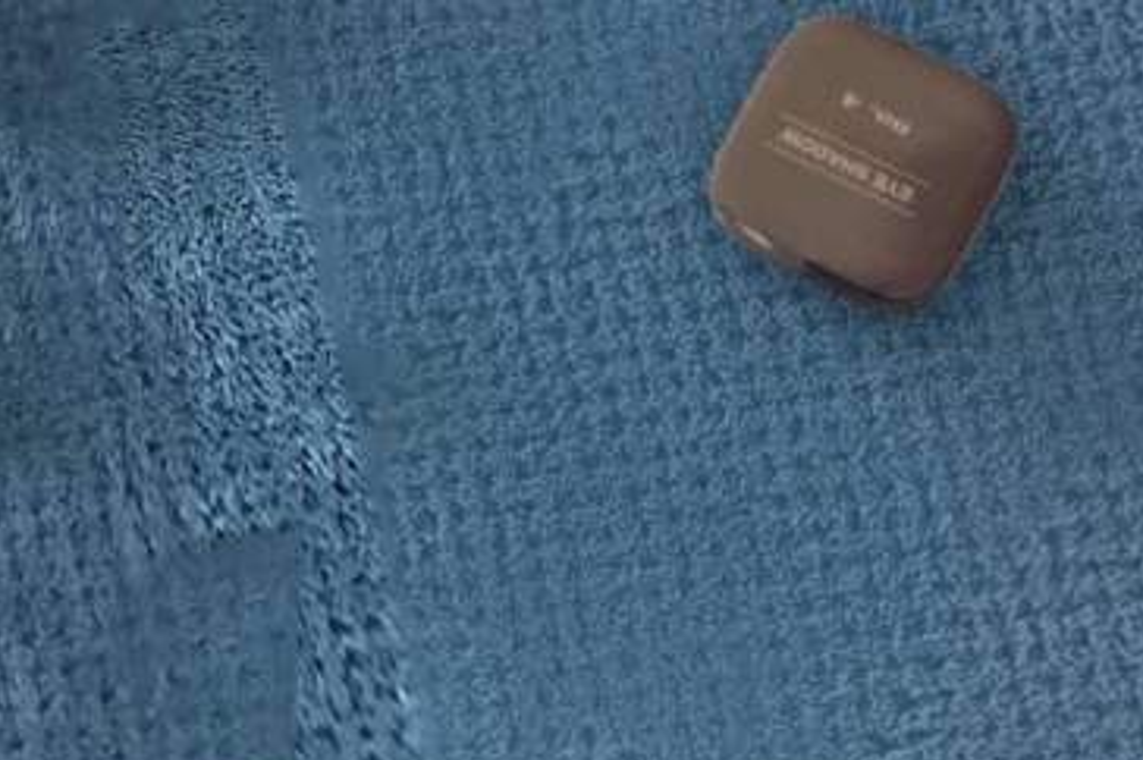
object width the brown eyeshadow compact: 2.1in
